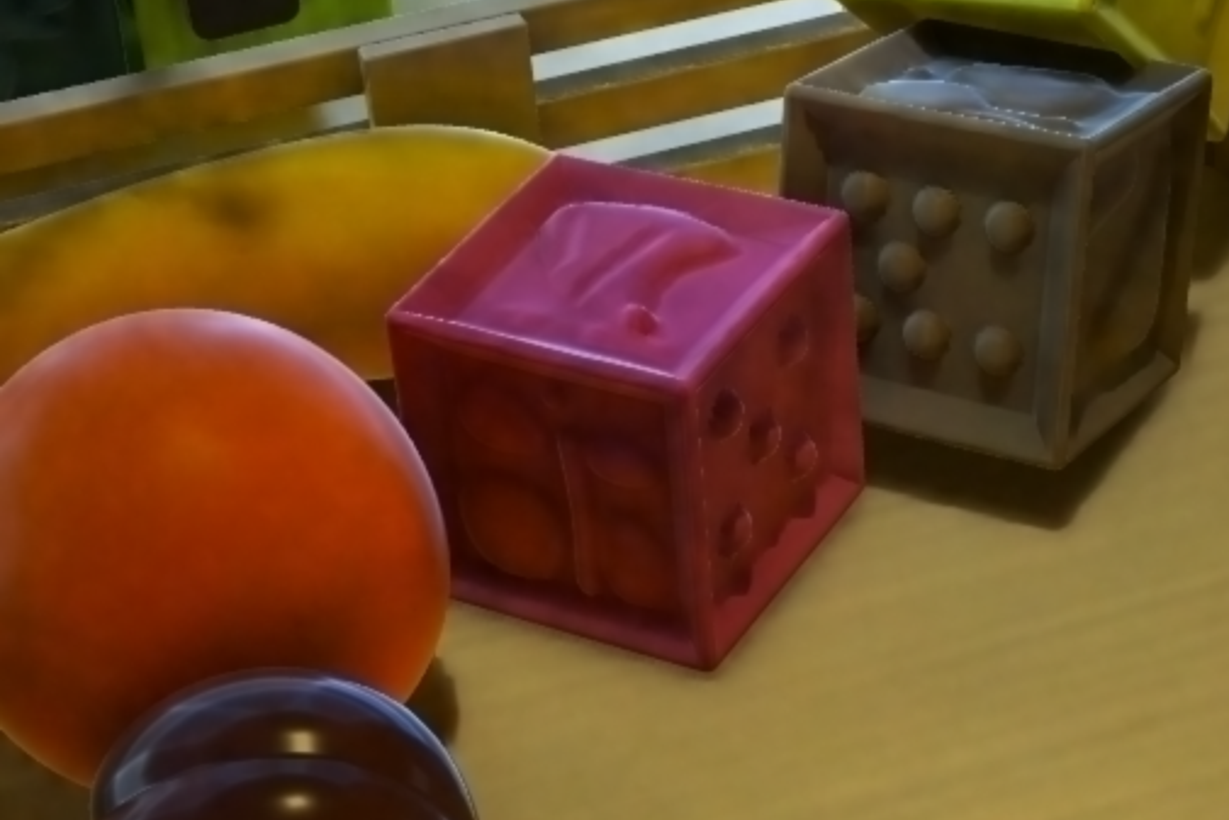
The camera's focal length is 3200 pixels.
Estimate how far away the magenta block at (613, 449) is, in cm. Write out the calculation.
True size: about 7.5 cm
Edges: (577, 634), (669, 175)
Apparent size = sqrt((669 - 577)^2 + (634 - 175)^2) = 468 px
Depth = focal length * true size / apparent size = 3200 * 7.5 / 468 = 51.3 cm
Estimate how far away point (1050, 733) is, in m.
0.48
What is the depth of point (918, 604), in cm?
50.5
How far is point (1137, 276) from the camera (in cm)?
52.7
